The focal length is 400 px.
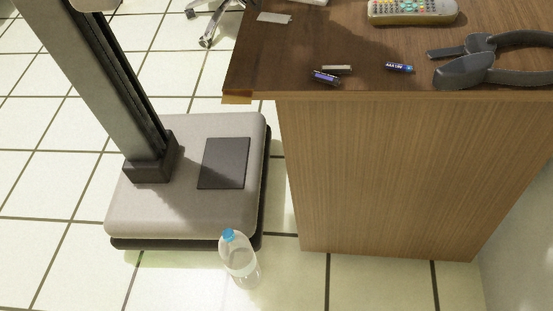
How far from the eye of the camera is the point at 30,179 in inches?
62.27

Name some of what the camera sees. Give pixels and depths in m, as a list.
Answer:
- dark battery (320, 77): 0.665 m
- clear water bottle (244, 262): 1.054 m
- black headset (473, 66): 0.609 m
- white flat rectangular block (281, 19): 0.785 m
- office chair (207, 39): 1.889 m
- blue battery (396, 67): 0.664 m

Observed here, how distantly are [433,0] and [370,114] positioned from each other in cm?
24.0

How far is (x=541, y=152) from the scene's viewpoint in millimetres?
746

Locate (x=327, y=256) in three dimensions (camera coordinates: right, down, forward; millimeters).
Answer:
(162, 318, 1258)

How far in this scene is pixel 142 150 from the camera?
116.5cm

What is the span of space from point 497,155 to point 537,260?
0.259 metres

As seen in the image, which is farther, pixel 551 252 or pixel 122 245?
pixel 122 245

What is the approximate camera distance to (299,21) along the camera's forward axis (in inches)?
30.69

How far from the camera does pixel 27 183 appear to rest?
5.161 feet

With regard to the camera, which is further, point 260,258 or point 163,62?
point 163,62

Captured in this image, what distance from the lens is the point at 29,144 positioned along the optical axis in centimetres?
169.6

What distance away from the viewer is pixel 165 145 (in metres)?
1.224

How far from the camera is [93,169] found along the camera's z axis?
5.165 feet

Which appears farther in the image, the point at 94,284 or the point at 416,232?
the point at 94,284

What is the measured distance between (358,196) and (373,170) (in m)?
0.114

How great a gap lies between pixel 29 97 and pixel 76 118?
0.321m

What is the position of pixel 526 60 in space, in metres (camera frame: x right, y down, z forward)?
(0.407, -0.155, 0.651)
